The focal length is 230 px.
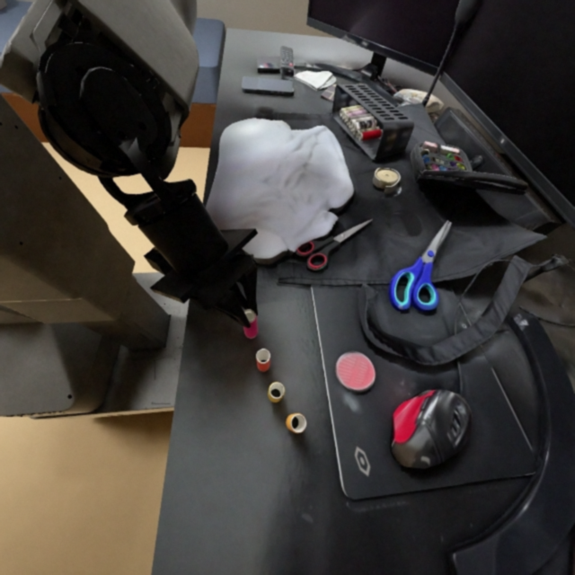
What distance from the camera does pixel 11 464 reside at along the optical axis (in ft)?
2.64

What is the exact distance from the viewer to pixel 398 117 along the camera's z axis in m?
0.51

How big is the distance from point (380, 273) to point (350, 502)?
1.039 feet

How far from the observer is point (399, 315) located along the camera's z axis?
0.38 metres

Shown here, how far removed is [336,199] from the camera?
1.541ft

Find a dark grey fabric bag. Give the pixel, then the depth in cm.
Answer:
[411,206], 46.8 cm

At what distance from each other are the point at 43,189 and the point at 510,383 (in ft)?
2.47

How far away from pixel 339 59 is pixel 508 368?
1.17 meters

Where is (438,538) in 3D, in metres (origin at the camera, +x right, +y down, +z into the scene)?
(0.165, 0.274, 0.253)

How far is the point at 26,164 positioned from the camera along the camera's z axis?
1.061 ft

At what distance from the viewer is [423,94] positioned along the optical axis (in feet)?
2.37

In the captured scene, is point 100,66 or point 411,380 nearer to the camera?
point 100,66

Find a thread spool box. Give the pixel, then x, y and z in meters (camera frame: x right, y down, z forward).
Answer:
(402, 128), at (0.247, -0.343, 0.499)

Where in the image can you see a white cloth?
[287,209]

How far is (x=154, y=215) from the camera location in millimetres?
175

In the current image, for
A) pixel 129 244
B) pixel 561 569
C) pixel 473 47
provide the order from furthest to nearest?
pixel 129 244 > pixel 473 47 > pixel 561 569

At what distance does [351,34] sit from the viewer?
2.372 feet

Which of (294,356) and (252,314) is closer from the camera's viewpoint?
(252,314)

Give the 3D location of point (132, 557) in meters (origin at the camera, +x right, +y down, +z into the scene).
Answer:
(-0.484, 0.843, 0.724)

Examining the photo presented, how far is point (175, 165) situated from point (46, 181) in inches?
60.73
